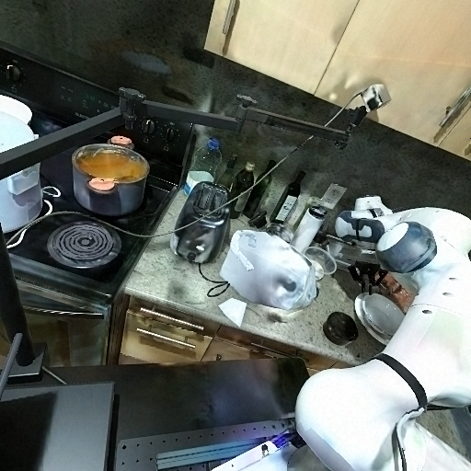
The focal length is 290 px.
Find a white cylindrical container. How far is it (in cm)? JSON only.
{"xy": [309, 222], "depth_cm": 107.3}
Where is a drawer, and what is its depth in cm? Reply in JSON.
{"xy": [144, 335], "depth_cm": 102.5}
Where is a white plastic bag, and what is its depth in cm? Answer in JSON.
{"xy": [271, 281], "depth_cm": 88.6}
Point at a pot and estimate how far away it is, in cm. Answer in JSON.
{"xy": [118, 199], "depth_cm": 89.5}
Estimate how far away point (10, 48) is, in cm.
96.3
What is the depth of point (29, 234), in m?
0.80
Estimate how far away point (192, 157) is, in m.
1.22
